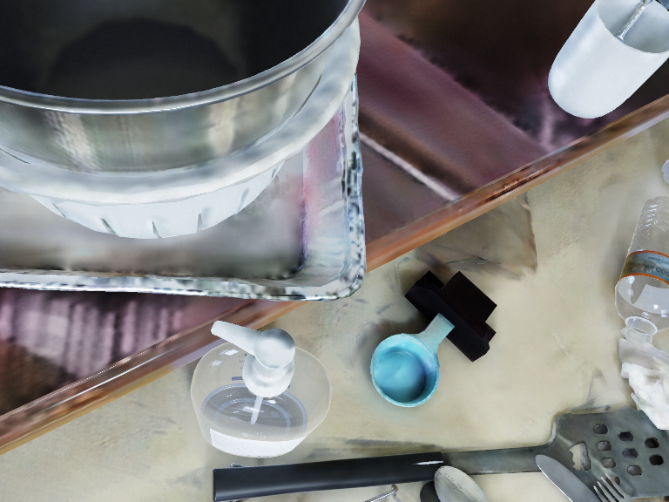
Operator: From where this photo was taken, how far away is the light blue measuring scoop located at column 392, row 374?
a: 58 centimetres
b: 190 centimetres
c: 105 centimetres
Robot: a
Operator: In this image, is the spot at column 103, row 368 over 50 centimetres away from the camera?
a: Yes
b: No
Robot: b
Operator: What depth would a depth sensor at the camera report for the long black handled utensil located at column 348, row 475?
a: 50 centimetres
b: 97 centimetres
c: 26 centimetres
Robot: a
